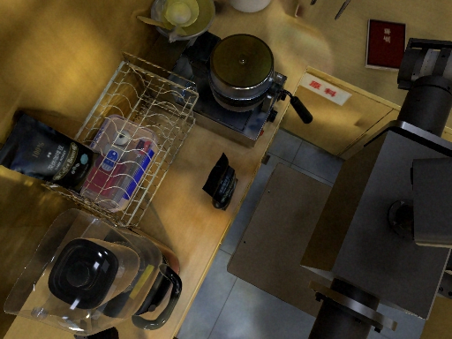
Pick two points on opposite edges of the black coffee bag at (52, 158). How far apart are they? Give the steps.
Physical span ≈ 21.1 cm
Endpoints: (8, 136), (88, 177)
Apparent span = √((88 − 8)² + (177 − 136)²) = 90 px
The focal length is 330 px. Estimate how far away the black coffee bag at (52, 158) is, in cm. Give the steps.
Depth = focal length × physical span / apparent span = 330 × 21.1 / 90 = 77.4 cm
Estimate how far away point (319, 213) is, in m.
1.480
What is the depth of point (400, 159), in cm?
60.9
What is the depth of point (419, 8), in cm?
130.0
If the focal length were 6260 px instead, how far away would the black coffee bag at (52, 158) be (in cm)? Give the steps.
Depth = focal length × physical span / apparent span = 6260 × 21.1 / 90 = 1467.6 cm
